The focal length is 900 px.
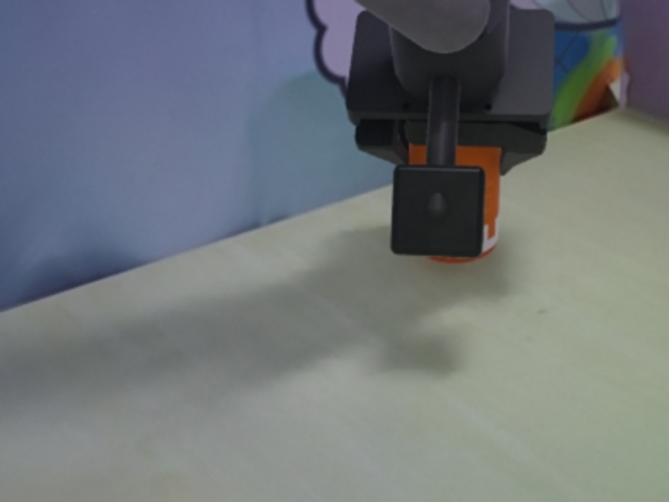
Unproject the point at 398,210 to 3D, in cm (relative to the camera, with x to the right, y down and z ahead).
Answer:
(2.9, -1.8, 40.9)

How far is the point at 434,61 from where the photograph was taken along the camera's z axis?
16.25 inches

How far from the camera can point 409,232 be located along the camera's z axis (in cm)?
40.9

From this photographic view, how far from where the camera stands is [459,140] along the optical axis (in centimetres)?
46.0

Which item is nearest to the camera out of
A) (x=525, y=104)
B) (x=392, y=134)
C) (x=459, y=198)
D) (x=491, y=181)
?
(x=459, y=198)

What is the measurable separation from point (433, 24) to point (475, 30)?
24 mm

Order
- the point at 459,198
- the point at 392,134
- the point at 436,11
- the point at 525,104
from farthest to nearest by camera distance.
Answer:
the point at 392,134
the point at 525,104
the point at 459,198
the point at 436,11

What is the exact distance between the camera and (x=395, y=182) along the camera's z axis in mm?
410

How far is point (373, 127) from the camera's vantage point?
18.81 inches

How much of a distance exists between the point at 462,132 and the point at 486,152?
5.1cm

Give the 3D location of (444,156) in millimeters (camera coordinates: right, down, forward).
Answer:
(50, -43, 410)

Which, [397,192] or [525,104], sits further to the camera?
[525,104]

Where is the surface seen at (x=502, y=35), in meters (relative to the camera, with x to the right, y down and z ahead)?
(0.077, -0.099, 0.415)

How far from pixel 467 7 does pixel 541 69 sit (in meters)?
0.076

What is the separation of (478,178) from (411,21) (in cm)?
7.6

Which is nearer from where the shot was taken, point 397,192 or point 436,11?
point 436,11

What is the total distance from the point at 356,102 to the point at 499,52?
7.5 centimetres

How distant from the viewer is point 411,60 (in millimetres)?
421

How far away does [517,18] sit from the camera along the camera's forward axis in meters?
0.460

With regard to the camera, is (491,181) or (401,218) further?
(491,181)

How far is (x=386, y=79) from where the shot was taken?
1.493 feet

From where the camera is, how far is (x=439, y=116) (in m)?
0.415

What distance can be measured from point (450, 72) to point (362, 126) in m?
0.074
